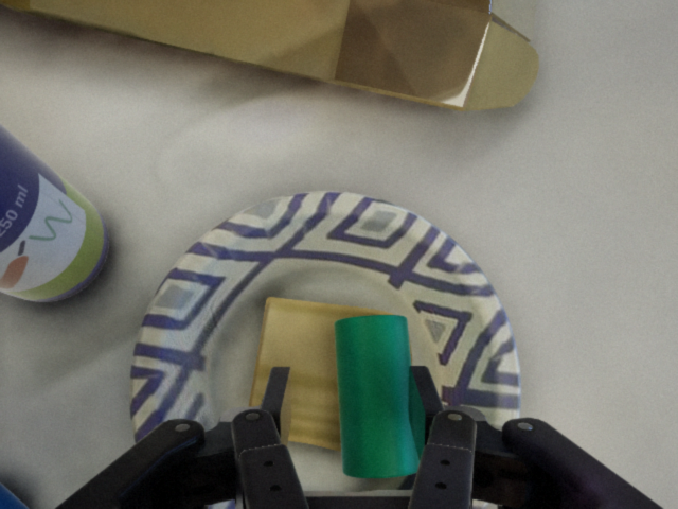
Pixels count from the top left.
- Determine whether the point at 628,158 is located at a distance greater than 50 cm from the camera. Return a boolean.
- false
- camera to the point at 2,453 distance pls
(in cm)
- approximately 21.7 cm
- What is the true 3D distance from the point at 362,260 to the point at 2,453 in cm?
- approximately 17.1 cm
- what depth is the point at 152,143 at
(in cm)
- approximately 25.7 cm
